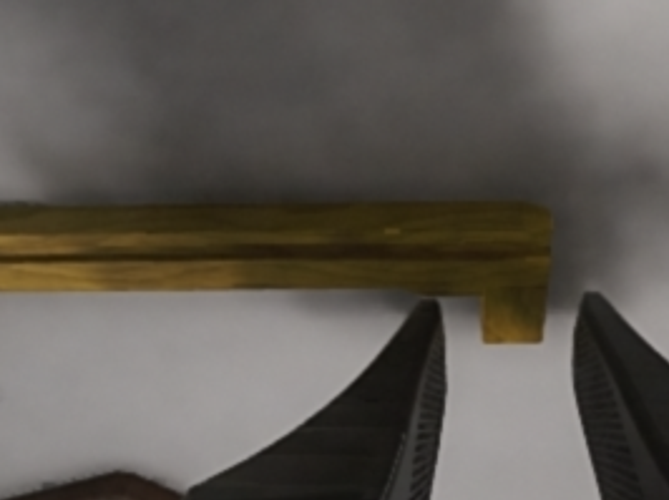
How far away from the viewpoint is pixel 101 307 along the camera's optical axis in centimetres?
16.2

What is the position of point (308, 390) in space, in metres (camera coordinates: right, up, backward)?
(-0.004, -0.043, -0.177)

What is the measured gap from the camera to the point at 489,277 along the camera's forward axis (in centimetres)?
11.0

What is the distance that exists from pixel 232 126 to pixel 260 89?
0.035 ft

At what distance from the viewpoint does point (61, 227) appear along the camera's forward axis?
0.419 ft

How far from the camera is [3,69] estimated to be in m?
0.112

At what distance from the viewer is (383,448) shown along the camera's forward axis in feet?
0.225

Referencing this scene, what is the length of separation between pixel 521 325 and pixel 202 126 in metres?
0.078

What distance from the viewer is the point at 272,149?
0.365 ft

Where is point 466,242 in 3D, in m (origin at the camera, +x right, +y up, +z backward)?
(0.028, 0.001, -0.108)

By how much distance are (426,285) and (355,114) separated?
0.128ft

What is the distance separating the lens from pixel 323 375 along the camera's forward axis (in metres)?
0.169

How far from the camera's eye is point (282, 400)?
0.184 m

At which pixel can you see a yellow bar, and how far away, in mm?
(451, 255), 110 mm
